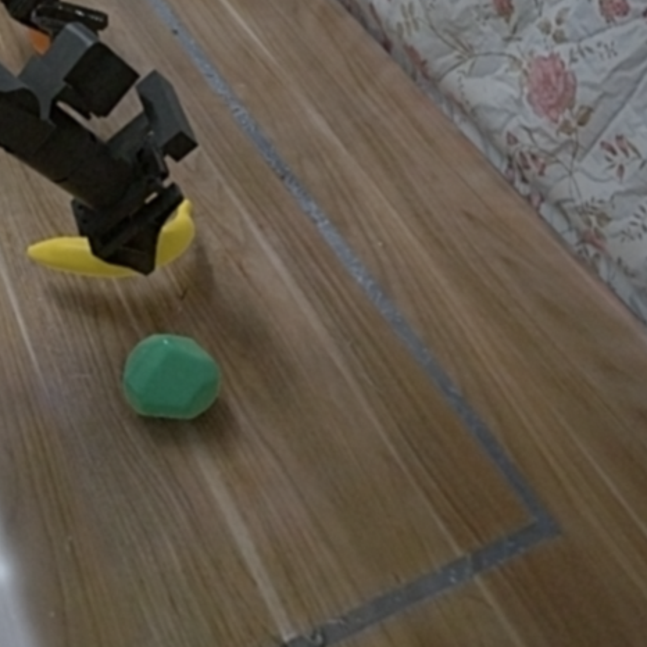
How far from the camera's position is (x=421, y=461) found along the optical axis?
811 mm

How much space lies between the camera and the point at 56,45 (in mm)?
675

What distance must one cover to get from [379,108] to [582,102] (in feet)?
1.026

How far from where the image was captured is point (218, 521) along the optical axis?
0.747 metres

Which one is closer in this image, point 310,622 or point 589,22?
point 310,622

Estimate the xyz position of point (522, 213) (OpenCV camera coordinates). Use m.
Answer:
(0.243, -0.135, 1.053)

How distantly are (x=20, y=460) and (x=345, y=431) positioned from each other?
0.981ft

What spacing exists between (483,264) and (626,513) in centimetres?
31.9

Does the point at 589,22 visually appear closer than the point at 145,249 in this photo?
No

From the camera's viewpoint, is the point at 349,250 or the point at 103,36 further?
the point at 103,36

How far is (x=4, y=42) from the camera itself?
115.2cm

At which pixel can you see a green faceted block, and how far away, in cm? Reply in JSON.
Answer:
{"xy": [178, 371], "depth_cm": 74.8}

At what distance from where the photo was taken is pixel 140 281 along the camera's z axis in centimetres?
90.9

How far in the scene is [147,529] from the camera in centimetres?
73.4

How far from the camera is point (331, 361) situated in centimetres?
87.3

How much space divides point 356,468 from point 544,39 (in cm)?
51.9

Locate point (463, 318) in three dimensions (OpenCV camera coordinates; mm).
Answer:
(150, -5, 932)

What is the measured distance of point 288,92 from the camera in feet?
3.788
